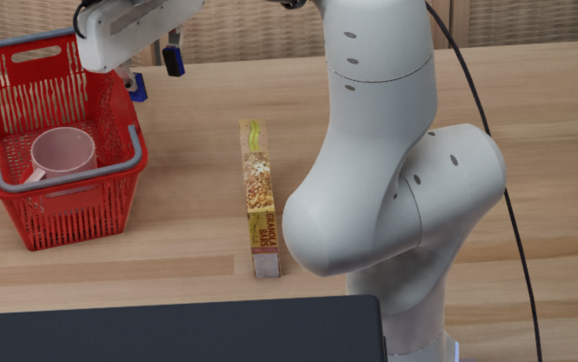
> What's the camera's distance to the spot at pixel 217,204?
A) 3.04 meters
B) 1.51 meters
A)
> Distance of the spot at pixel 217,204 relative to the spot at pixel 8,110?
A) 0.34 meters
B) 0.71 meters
A)
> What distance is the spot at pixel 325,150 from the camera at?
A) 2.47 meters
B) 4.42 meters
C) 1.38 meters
A)
